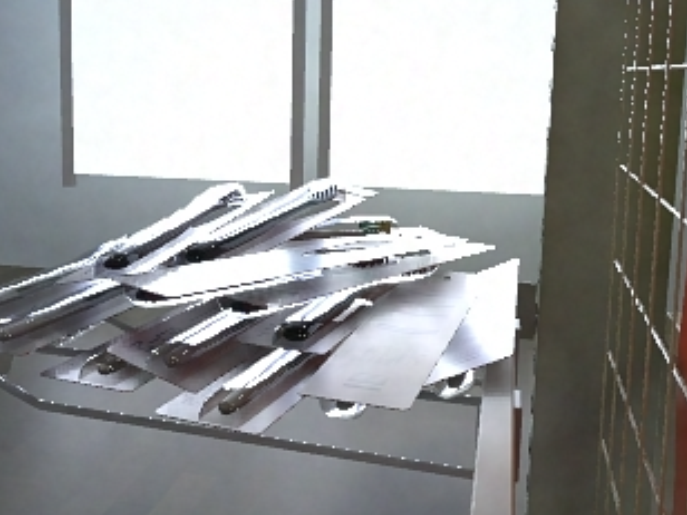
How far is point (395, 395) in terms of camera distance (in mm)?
417

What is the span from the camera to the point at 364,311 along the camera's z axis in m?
0.544

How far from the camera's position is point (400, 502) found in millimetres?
1716

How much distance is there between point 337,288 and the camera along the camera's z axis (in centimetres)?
49.2

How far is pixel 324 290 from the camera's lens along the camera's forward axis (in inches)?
19.13

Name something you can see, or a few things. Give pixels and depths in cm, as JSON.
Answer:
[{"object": "packet", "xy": [415, 264], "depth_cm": 56.4}]

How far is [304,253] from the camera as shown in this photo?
52.2 cm

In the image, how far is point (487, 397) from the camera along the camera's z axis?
0.429 metres
